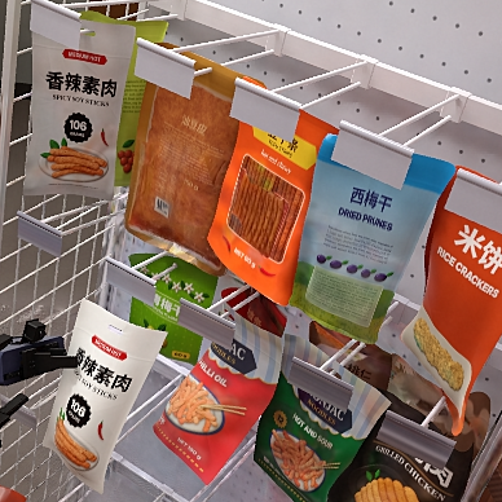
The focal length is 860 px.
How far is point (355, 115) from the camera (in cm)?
118.5
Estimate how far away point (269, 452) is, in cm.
119.4
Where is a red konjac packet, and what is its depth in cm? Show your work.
Position in the image: (212, 405)
Edge pixels: (192, 370), (263, 411)
Size in pixels = sqrt((263 - 192)^2 + (411 - 370)^2) = 82 px
Real size ≈ 11.2 cm
Depth = focal length * real size / size in pixels = 860 * 11.2 / 82 = 117.5 cm
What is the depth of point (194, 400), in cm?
117.1
